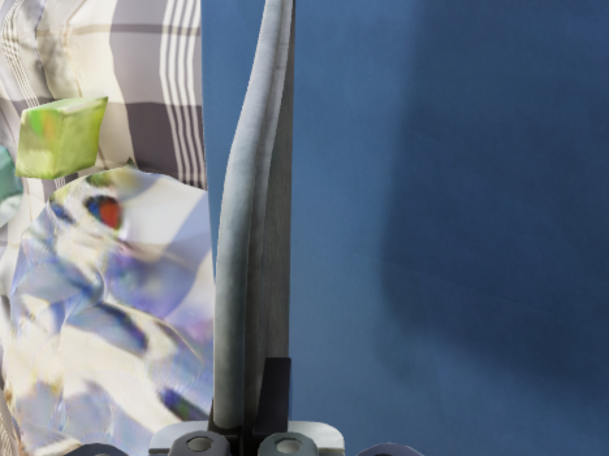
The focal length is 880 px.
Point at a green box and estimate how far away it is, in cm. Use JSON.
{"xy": [43, 138], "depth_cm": 96.0}
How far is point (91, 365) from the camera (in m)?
1.056
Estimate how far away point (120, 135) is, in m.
0.937
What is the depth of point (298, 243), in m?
0.510
